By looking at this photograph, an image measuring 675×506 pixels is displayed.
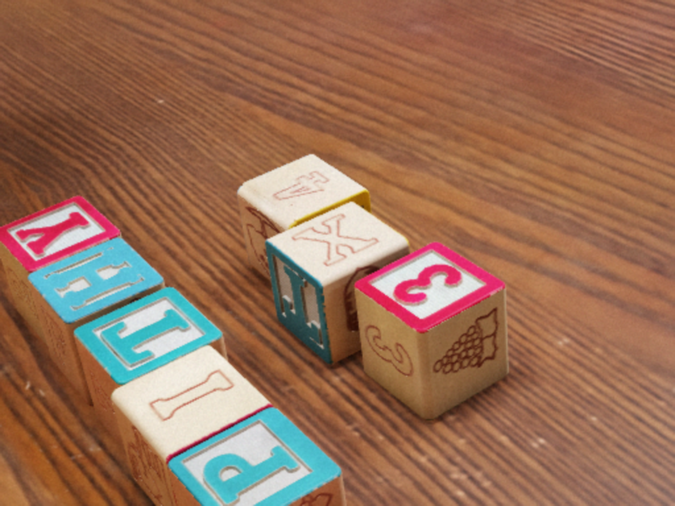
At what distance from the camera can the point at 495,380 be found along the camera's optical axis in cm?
33.4

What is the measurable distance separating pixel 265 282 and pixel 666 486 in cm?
14.4

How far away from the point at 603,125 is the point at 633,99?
0.076ft

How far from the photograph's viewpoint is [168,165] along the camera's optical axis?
1.497ft

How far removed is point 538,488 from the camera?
30.2cm

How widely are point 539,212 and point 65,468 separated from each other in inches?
6.83

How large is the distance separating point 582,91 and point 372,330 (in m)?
0.184

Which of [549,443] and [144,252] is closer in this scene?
[549,443]

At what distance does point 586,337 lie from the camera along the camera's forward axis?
348 millimetres

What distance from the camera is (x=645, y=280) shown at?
36.7 cm

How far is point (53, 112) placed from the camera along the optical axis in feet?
1.651

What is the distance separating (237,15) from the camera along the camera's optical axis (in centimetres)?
56.7

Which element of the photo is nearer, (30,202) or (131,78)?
(30,202)

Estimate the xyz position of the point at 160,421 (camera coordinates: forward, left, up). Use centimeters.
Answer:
(29.1, 4.2, -4.0)

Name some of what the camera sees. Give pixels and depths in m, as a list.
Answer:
- red topped block [402,324]: 0.313 m
- alphabet block [156,428]: 0.289 m

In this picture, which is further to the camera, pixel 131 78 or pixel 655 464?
pixel 131 78

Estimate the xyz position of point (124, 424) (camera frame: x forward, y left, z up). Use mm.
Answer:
(301, 52, -42)

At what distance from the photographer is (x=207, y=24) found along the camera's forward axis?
562 millimetres
